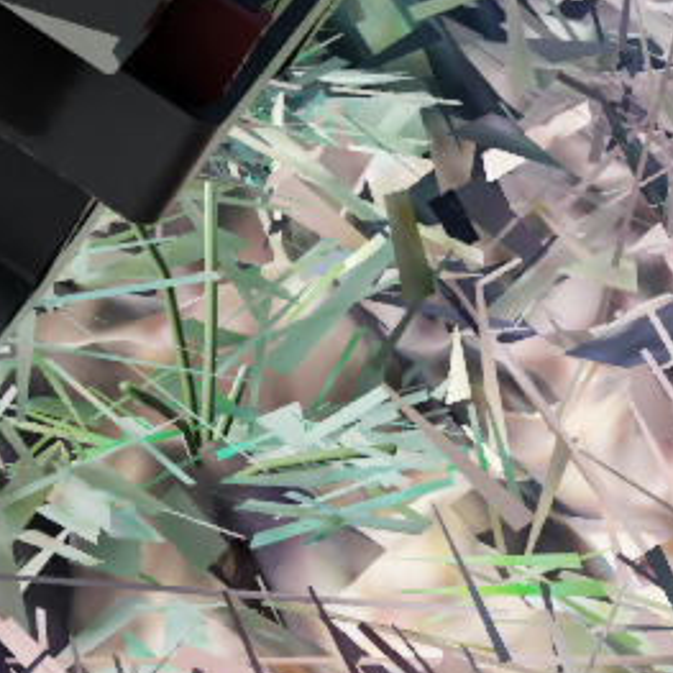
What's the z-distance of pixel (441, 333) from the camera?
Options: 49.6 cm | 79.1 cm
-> 49.6 cm
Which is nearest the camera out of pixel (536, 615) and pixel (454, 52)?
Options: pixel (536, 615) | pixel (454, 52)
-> pixel (536, 615)
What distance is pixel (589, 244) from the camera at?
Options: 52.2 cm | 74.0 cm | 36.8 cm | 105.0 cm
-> 52.2 cm
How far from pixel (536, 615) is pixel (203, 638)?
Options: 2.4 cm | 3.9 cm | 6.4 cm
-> 3.9 cm
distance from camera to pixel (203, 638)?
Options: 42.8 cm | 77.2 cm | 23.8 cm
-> 42.8 cm
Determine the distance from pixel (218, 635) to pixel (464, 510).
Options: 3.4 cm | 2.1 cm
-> 3.4 cm
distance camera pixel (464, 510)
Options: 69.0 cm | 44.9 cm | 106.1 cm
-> 44.9 cm
